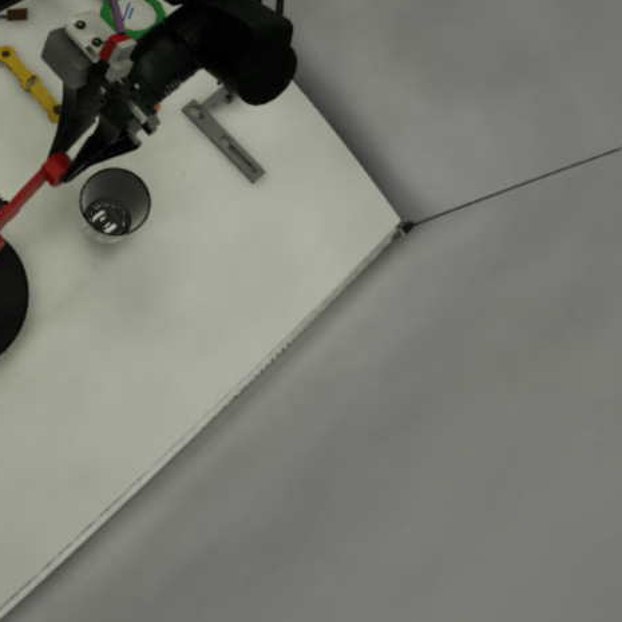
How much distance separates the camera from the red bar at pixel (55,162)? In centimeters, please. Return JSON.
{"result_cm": 39.3}
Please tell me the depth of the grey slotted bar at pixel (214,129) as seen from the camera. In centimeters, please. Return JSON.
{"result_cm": 73.0}
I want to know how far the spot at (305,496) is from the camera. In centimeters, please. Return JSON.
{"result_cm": 41.0}
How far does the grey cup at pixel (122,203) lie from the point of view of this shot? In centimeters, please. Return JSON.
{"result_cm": 64.7}
